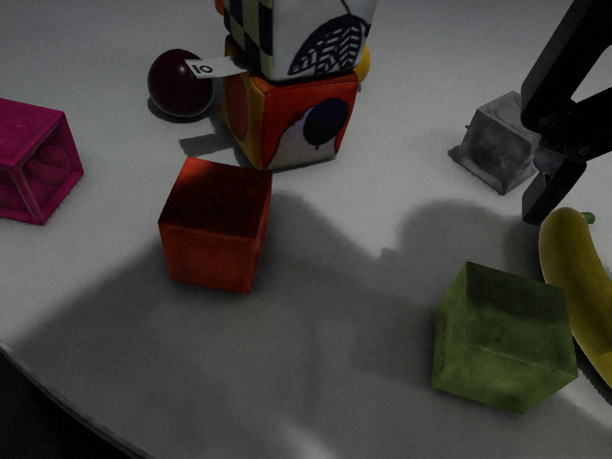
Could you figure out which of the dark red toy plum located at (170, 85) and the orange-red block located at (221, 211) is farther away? Of the dark red toy plum located at (170, 85) and the orange-red block located at (221, 211), the more remote from the camera is the dark red toy plum.
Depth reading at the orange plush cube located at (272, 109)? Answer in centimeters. The estimated depth of the orange plush cube located at (272, 109) from the camera is 30.2 cm.
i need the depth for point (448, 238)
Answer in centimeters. In camera coordinates, point (448, 238) has a depth of 33.3 cm.
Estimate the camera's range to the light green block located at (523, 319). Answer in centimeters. The distance between the camera and the light green block located at (523, 319) comes out to 22.8 cm.
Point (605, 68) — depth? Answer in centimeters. Point (605, 68) lies at roughly 56.3 cm from the camera.
